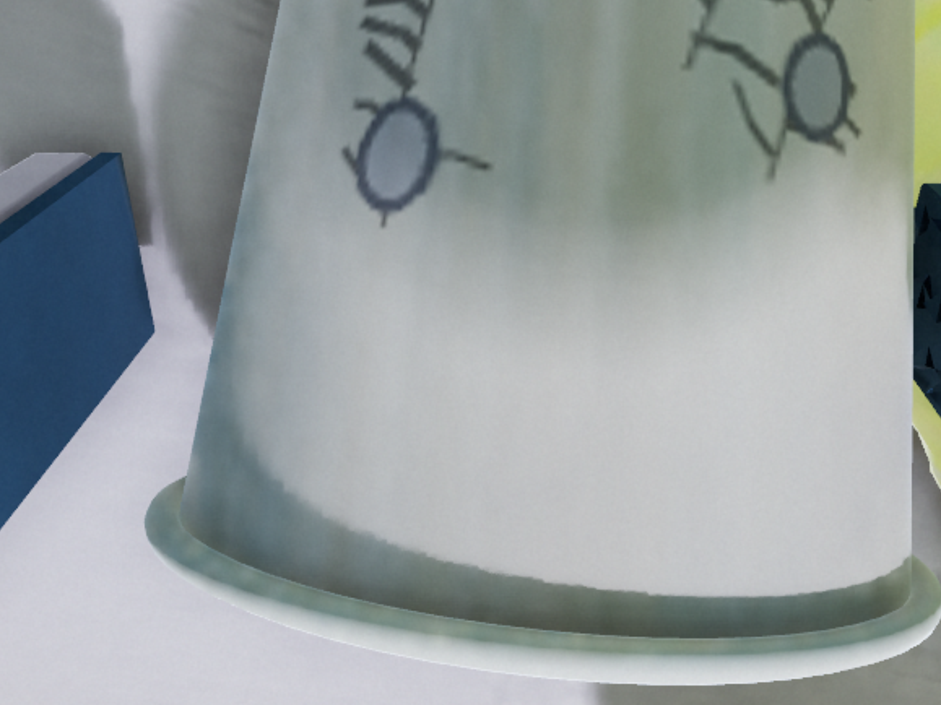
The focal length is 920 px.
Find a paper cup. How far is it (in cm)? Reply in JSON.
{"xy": [527, 168], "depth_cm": 6.1}
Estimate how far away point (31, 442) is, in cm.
7.6
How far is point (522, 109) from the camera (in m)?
0.061
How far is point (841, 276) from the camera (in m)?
0.066
